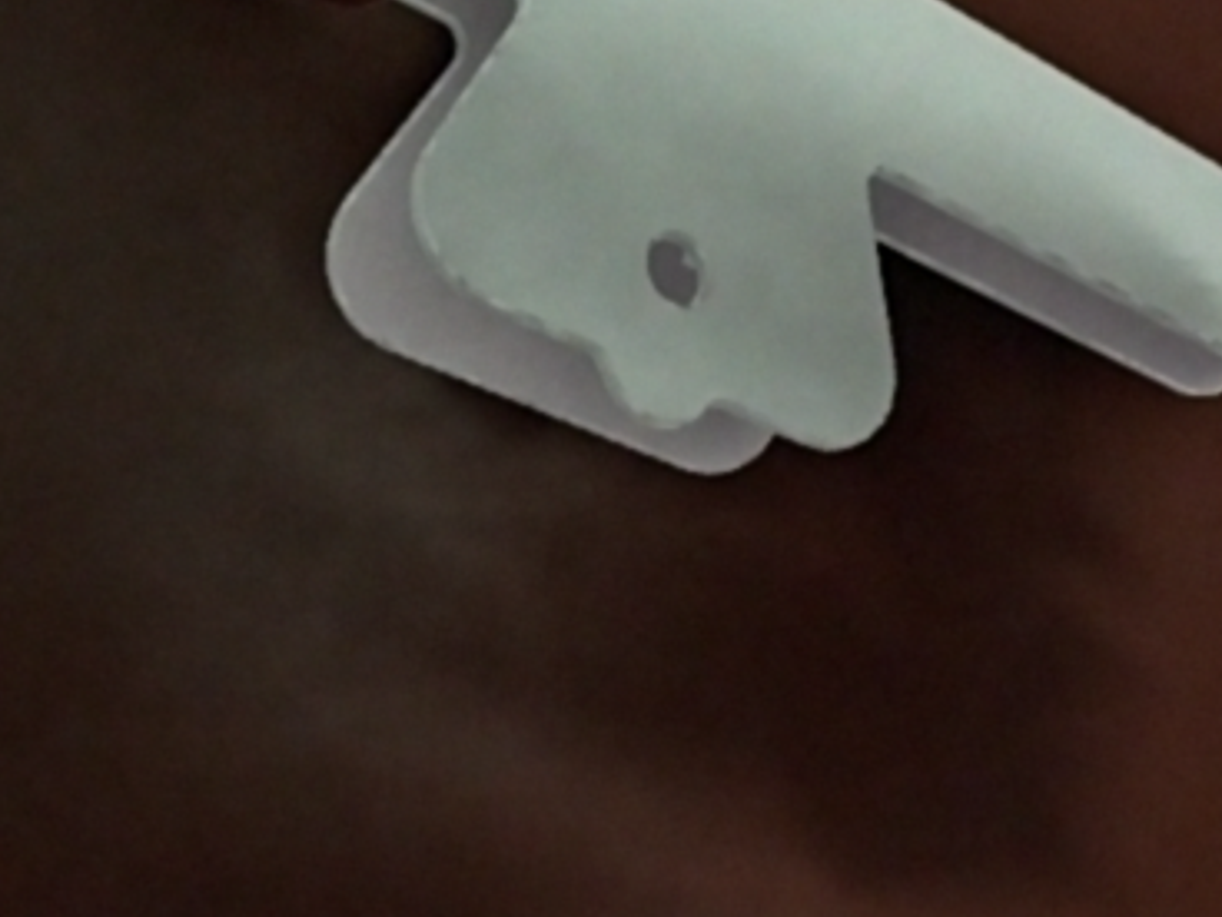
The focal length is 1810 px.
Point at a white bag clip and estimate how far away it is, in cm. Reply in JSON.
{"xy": [655, 98], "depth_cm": 14.2}
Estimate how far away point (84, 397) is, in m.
0.140
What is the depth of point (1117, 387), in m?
0.183
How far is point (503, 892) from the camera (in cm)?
16.2
